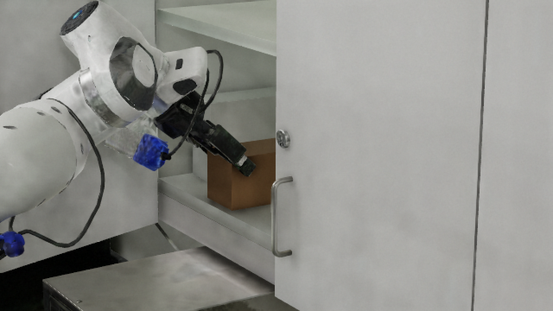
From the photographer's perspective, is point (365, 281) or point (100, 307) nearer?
point (365, 281)

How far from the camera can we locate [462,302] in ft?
4.640

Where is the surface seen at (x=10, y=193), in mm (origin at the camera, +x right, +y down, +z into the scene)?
(-283, 41, 1366)

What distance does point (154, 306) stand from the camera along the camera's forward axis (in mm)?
1739

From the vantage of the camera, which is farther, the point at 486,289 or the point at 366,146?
the point at 366,146

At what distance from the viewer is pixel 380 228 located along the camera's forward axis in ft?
5.005

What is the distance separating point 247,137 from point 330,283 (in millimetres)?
468

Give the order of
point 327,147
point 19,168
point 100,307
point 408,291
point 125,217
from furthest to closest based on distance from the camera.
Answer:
point 125,217, point 100,307, point 327,147, point 408,291, point 19,168

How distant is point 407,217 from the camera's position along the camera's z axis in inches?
58.19

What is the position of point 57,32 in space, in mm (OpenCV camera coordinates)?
(-313, -176, 1835)

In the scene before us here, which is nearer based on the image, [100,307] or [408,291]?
[408,291]

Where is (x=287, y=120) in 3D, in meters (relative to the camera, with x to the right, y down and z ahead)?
(0.014, -0.045, 1.667)

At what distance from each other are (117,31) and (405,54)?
0.455 m

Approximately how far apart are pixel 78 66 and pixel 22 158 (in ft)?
1.733

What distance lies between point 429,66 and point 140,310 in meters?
0.564

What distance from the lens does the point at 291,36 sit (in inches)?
64.21

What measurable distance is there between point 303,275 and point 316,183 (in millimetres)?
135

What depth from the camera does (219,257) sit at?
75.79 inches

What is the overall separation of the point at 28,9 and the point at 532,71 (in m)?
0.800

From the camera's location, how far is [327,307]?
1.648 metres

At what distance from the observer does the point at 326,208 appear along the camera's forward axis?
1.618 metres

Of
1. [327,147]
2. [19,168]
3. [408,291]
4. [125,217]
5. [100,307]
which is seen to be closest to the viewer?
[19,168]

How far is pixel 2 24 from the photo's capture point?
5.764 ft
